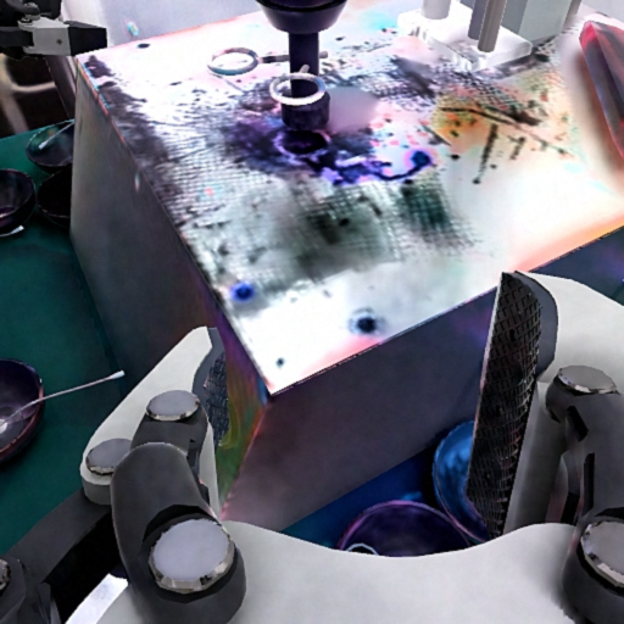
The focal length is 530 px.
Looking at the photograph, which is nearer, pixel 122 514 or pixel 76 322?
pixel 122 514

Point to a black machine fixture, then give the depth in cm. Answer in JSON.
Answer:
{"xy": [313, 109], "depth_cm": 28.9}

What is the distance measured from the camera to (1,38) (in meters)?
0.37

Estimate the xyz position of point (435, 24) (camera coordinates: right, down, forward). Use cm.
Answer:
(8.5, -19.8, 36.4)

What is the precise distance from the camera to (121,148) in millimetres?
303

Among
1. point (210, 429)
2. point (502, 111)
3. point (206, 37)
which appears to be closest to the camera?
point (210, 429)

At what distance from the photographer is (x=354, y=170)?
27.4 centimetres

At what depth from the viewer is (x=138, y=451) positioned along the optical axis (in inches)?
2.43

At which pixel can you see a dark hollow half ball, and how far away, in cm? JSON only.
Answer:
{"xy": [27, 418], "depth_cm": 36.3}

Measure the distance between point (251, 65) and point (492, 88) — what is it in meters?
0.15

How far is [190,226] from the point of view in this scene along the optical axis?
0.25m

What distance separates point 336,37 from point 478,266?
0.23m

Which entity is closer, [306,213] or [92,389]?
[306,213]

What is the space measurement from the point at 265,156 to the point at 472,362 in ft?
0.50

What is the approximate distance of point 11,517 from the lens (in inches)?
12.83

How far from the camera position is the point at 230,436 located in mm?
221

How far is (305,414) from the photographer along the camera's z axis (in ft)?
0.71

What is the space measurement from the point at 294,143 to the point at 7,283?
0.30 metres

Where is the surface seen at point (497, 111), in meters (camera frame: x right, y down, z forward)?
(0.108, -0.117, 0.307)
